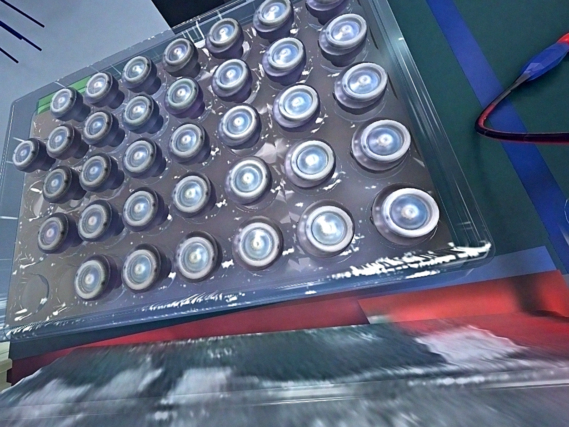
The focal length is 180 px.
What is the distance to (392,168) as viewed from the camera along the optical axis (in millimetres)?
117

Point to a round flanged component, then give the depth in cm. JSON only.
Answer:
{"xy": [105, 89], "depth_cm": 18.6}

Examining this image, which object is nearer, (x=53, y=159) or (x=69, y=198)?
(x=69, y=198)

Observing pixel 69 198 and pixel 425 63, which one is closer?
pixel 425 63

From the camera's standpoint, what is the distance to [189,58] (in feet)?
0.56

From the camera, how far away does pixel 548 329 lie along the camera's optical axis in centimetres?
9.6

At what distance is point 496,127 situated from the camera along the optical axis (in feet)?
0.45

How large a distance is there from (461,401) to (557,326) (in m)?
0.08

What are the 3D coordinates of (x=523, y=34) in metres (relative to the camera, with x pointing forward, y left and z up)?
(0.143, -0.189, 0.141)

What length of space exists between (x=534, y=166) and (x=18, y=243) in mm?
480

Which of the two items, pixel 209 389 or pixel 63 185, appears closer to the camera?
pixel 209 389

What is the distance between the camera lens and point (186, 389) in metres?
0.10

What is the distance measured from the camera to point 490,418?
6.8 cm

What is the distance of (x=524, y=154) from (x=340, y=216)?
0.14 metres

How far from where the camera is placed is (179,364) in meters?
0.12

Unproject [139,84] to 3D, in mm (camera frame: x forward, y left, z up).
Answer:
(180, 145, 128)

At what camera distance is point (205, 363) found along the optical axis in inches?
4.77

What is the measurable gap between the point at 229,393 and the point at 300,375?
0.04 meters
